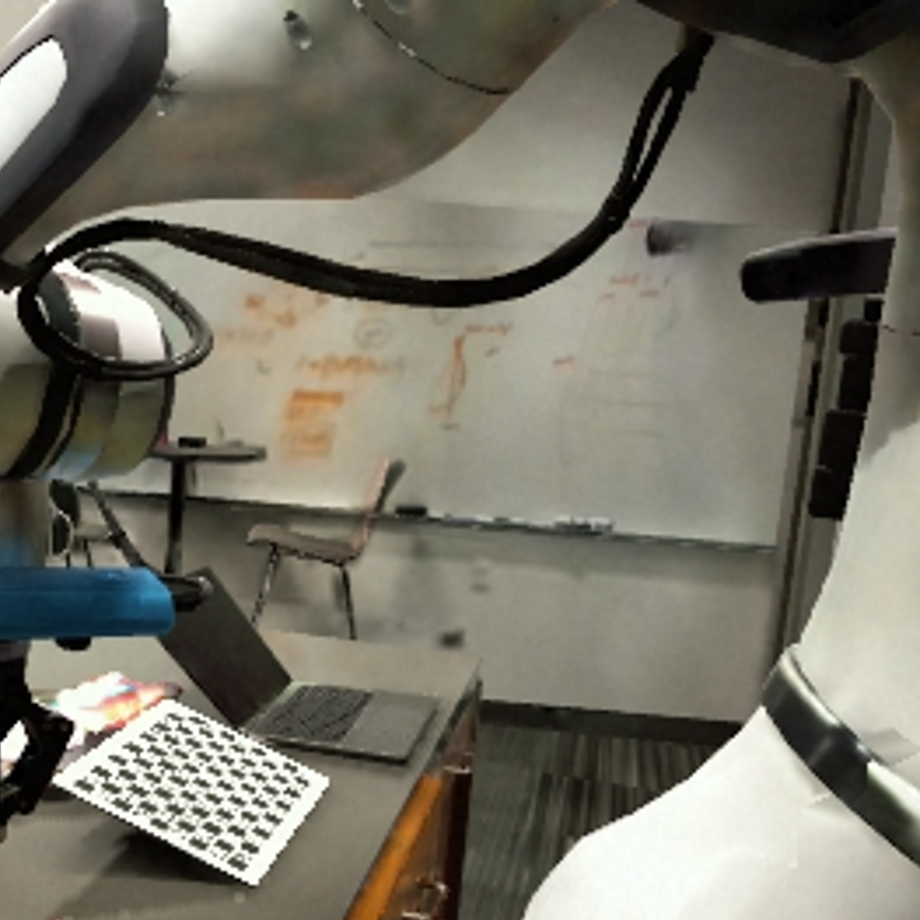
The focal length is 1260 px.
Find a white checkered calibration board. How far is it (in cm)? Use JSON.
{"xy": [225, 830], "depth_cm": 118.0}
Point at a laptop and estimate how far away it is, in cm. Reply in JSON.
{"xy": [379, 736], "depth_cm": 154.7}
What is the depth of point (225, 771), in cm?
130.6
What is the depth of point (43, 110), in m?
0.423
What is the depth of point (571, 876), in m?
0.352
